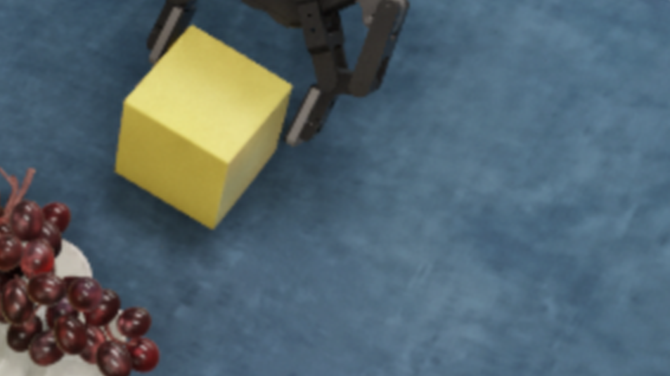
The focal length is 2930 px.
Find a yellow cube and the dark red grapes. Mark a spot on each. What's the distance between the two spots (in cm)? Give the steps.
Yellow cube: pixel (207, 105), depth ≈ 164.7 cm
Dark red grapes: pixel (41, 270), depth ≈ 157.1 cm
Difference across the image ≈ 12.2 cm
Depth difference = 164.7 - 157.1 = 7.6 cm
Distance = √(difference across the image² + depth difference²) = √(12.2² + 7.6²) = 14.4 cm
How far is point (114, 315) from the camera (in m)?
1.57
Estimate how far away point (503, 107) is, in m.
1.76
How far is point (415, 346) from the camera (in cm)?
165.7
